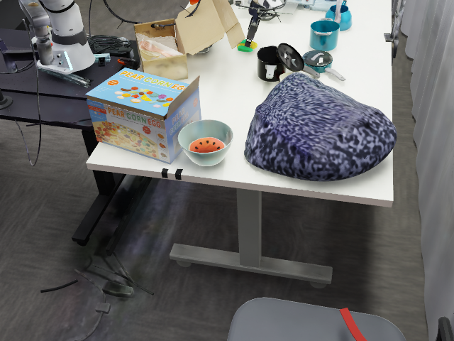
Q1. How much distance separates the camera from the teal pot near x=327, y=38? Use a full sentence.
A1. In camera coordinates, the teal pot near x=327, y=38 has a depth of 1.99 meters.

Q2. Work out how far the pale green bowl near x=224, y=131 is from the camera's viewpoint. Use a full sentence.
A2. The estimated depth of the pale green bowl near x=224, y=131 from the camera is 1.57 meters.

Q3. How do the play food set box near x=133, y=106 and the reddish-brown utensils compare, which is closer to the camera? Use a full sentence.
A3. Between the play food set box near x=133, y=106 and the reddish-brown utensils, the one that comes first in depth is the play food set box.

